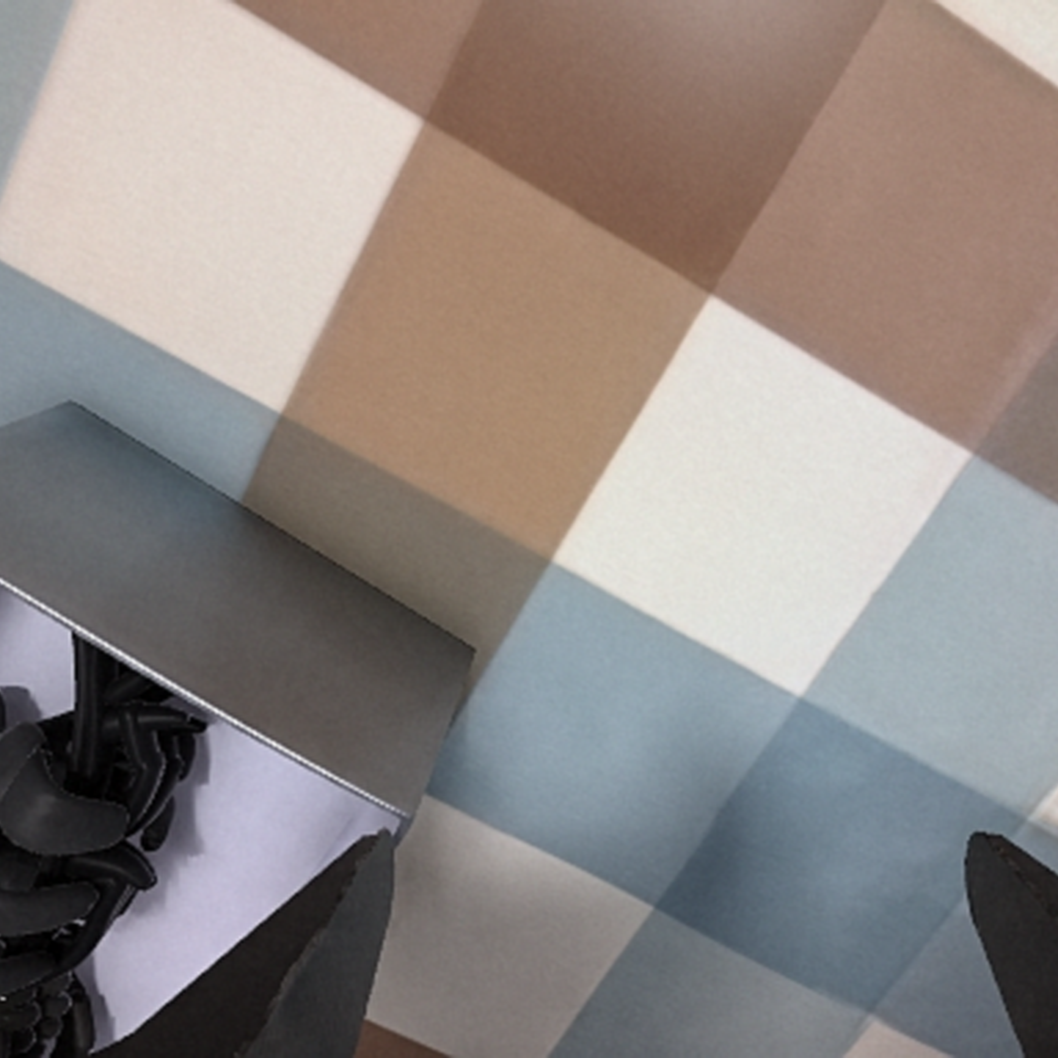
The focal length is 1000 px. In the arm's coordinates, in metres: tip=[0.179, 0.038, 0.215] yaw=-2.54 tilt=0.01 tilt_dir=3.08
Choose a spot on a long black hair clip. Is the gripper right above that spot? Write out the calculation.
Long black hair clip: pixel (92, 714)
Where the gripper would land: (646, 471)
Error right in the picture: about -0.104 m
Error up in the picture: about -0.039 m
Picture right, in the arm's axes = (cos(yaw), sin(yaw)) = (cos(-2.54), sin(-2.54)) = (-0.824, -0.566)
Picture up, in the arm's axes = (-sin(yaw), cos(yaw)) = (0.566, -0.824)
Move = error right * picture right + error up * picture up = -0.104 * (-0.824, -0.566) + (-0.039) * (0.566, -0.824) = (0.064, 0.091) m
Target = tip + move = (0.179, 0.038) + (0.064, 0.091) = (0.243, 0.129) m
Distance to move = sqrt(0.064^2 + 0.091^2) = 0.111 m
Lined up (within 0.02 m)? 0.111 >= 0.02, so no
